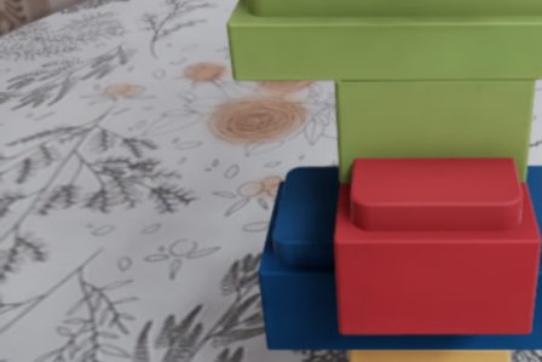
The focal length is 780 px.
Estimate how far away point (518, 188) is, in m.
0.122
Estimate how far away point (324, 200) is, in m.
0.154
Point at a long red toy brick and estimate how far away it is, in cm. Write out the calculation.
Position in the image: (438, 258)
Opposite edges: (333, 245), (540, 245)
Span in pixels = 540 - 333 = 207 px
True span ≈ 3.1 cm
Distance = focal length · true span / span in pixels = 780 · 3.1 / 207 = 11.7 cm
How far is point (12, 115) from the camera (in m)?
0.323
